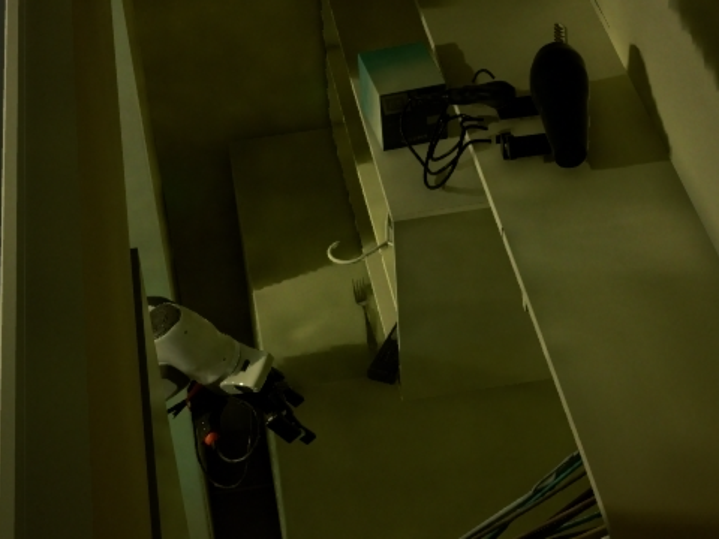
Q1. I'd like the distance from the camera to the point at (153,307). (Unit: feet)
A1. Approx. 9.0 ft.

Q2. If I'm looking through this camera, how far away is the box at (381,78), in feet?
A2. Approx. 9.0 ft.

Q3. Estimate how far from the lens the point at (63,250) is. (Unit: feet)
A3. Approx. 6.2 ft.

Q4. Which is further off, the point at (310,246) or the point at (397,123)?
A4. The point at (310,246).

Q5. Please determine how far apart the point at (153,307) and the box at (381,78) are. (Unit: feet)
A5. Approx. 1.7 ft.

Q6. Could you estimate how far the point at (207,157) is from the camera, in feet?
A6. Approx. 11.5 ft.

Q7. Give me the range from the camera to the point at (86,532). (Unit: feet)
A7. Approx. 5.1 ft.

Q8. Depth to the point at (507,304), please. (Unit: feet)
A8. Approx. 9.1 ft.

